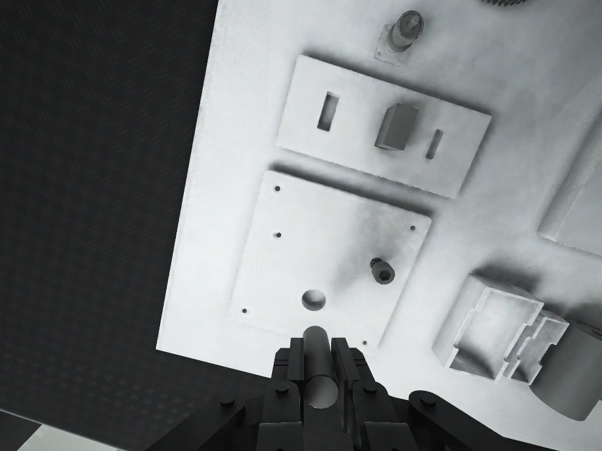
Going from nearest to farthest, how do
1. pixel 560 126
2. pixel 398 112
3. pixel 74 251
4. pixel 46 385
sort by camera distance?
pixel 398 112, pixel 560 126, pixel 74 251, pixel 46 385

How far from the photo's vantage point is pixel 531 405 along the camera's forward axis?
0.221 meters

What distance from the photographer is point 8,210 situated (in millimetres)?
192

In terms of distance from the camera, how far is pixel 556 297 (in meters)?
0.197

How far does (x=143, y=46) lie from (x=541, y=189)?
0.263m

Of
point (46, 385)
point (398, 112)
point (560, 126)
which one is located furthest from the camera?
point (46, 385)

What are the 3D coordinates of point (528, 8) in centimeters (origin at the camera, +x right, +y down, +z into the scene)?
(12.4, -11.9, 15.3)

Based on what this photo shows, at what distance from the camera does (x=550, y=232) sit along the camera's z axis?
175 millimetres

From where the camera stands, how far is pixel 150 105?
0.173 metres

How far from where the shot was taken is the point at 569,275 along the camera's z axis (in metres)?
0.192

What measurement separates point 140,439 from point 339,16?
36.2cm

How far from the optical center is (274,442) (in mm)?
71

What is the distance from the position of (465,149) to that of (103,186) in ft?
0.768

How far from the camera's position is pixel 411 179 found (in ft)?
0.553

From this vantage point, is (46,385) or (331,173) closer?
(331,173)

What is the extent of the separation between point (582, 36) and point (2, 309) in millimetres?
430

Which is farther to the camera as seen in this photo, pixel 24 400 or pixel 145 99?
pixel 24 400

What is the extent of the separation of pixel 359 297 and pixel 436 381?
0.103m

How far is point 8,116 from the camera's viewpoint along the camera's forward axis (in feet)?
0.577

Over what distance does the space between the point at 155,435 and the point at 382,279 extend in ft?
0.817

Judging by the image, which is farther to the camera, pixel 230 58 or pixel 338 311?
pixel 338 311

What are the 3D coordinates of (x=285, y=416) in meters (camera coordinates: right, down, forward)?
(-0.005, 0.060, 0.086)

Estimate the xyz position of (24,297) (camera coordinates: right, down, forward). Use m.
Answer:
(-0.212, 0.055, 0.209)
